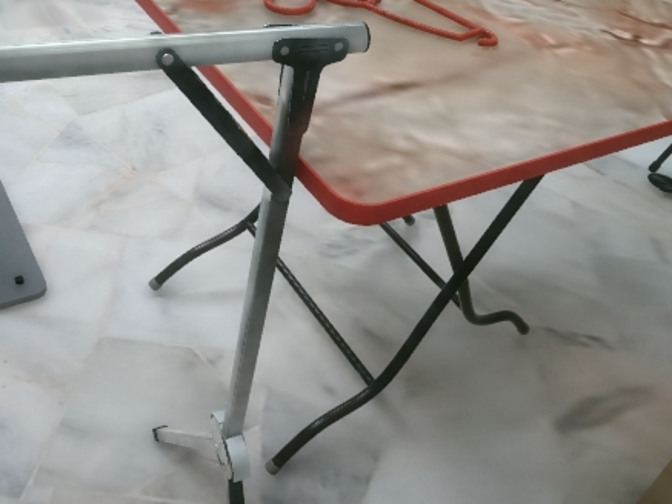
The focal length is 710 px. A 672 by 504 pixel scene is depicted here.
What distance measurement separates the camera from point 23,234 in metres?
1.501

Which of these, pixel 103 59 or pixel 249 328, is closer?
pixel 103 59

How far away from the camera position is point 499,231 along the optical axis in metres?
1.083

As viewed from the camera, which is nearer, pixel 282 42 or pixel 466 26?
pixel 282 42

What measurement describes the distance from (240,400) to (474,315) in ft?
2.005

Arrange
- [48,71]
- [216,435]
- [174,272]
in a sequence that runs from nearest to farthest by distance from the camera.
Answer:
[48,71] → [216,435] → [174,272]

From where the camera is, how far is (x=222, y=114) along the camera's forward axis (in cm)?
51.0

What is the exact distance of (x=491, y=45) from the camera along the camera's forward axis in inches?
31.22

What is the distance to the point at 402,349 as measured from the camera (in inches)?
45.66

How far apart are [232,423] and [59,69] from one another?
477mm

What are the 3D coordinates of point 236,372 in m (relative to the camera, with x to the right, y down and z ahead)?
(-0.106, 0.128, 0.750)

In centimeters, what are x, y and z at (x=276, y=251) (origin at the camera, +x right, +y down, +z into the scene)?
(-5.3, 0.0, 63.8)

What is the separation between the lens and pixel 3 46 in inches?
16.77

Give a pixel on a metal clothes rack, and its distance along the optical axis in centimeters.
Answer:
(309, 59), 51.2 centimeters

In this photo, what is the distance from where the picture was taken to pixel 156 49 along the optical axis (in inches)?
18.12

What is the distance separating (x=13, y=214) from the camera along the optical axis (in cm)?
154.4

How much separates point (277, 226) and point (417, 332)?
1.906ft

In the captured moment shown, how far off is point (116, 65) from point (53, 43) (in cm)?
3.8
